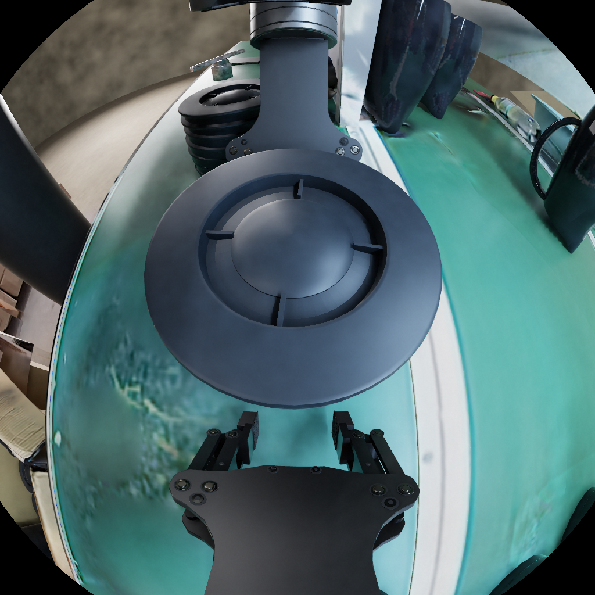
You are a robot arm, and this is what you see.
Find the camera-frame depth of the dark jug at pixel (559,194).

~19.0 cm

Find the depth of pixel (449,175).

~26.5 cm

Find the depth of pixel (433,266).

~7.9 cm

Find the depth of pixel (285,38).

~9.2 cm

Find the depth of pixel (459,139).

~31.9 cm

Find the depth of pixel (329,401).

~6.2 cm

